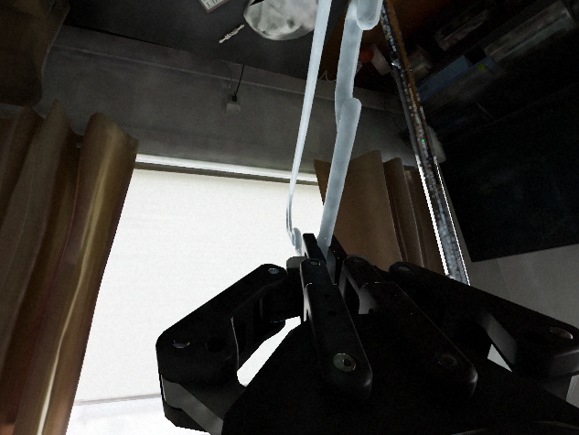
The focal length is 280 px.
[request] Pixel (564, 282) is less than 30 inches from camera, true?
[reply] Nope.
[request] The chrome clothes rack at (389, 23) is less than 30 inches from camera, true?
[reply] Yep.
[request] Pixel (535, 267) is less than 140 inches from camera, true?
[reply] Yep.
